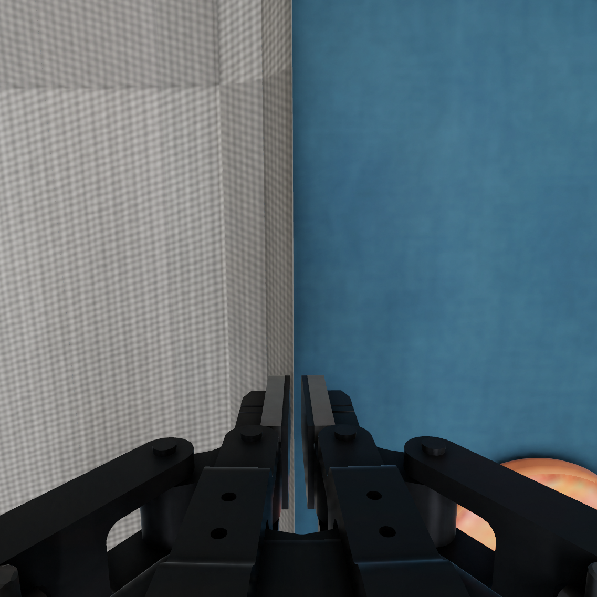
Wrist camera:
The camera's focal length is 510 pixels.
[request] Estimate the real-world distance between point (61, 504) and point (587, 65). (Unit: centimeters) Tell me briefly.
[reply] Straight-line distance, point (61, 504) to point (587, 65): 20.6 cm.
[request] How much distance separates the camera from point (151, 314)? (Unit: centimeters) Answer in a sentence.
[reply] The estimated depth of point (151, 314) from the camera is 19.1 cm.
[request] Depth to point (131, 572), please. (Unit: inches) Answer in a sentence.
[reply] The distance from the camera to point (131, 572) is 4.0 in.
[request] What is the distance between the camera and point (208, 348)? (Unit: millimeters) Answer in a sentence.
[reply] Measured from the camera, point (208, 348) is 192 mm away.
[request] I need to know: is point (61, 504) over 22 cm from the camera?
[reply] no
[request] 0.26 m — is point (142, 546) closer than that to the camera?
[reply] yes
